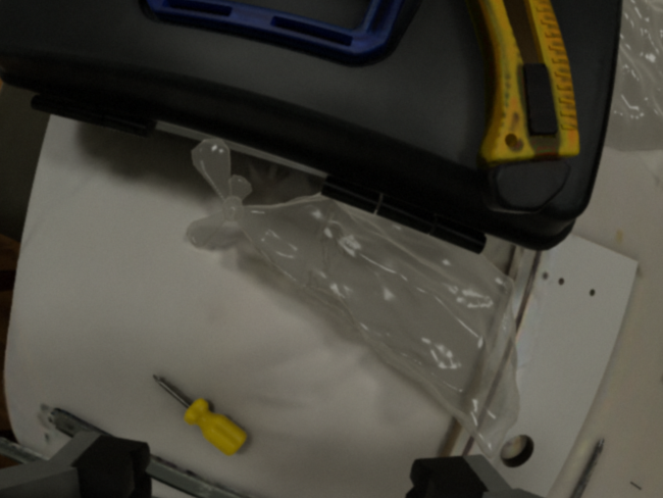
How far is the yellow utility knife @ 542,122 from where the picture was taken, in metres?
Estimated at 0.15 metres.

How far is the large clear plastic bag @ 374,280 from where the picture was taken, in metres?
Estimated at 0.24 metres.

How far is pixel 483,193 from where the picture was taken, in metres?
Estimated at 0.17 metres.

